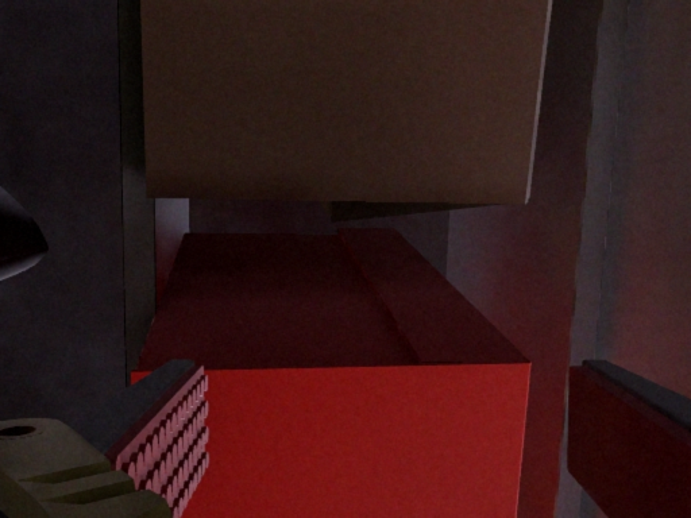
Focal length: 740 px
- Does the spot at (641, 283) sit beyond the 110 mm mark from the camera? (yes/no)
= Yes
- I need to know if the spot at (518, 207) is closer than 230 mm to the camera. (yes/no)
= No
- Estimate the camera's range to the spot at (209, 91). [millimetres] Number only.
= 219
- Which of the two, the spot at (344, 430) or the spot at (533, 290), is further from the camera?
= spot at (533, 290)
